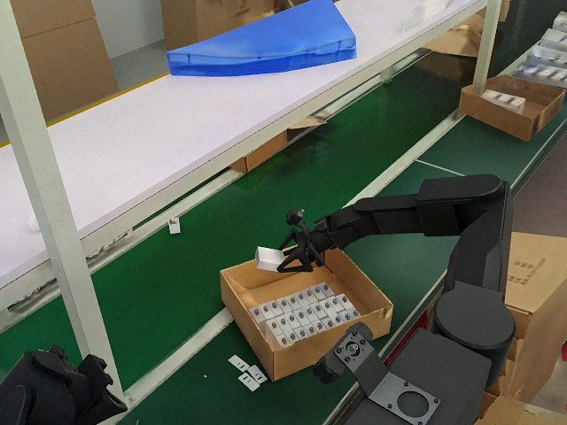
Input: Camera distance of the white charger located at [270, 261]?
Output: 1.33 meters
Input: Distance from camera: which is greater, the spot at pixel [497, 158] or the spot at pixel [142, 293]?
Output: the spot at pixel [497, 158]
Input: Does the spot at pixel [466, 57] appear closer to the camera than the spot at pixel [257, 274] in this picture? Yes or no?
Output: no
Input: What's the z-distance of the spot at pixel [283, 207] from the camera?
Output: 1.86 meters
